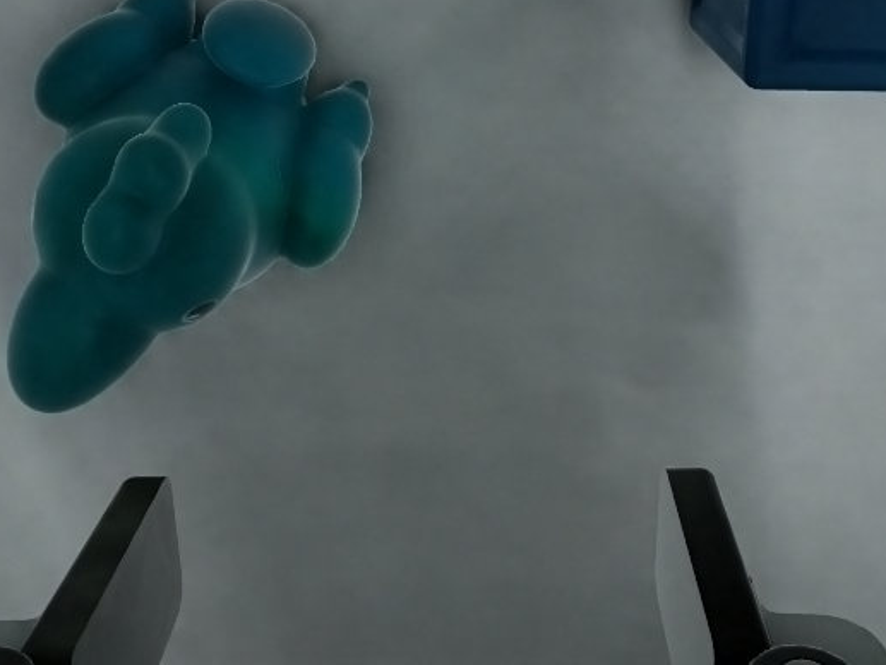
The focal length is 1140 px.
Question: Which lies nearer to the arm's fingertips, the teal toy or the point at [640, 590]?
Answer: the teal toy

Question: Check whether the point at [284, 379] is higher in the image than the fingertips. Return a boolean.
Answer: true

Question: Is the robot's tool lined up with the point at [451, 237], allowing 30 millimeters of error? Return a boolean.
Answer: true

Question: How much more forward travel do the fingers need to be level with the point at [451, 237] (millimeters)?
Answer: about 83 millimeters

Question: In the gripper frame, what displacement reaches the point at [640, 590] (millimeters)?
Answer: right 43 millimeters, down 76 millimeters, forward 84 millimeters

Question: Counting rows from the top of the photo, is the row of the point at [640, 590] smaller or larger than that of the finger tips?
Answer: larger

